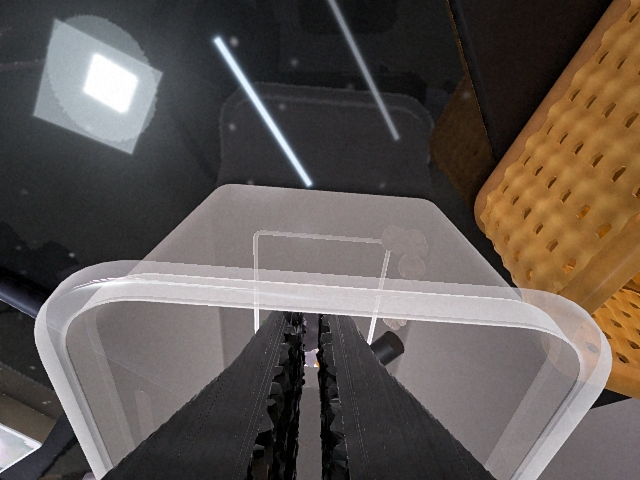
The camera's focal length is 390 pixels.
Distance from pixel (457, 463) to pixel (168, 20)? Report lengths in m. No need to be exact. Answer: ~0.09 meters
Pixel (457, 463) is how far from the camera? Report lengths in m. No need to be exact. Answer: The camera is 0.04 meters from pixel (457, 463).
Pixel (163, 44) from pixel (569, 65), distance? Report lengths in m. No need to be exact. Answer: They're about 0.09 meters apart.
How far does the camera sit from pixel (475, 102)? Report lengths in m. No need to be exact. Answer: 0.09 meters from the camera.
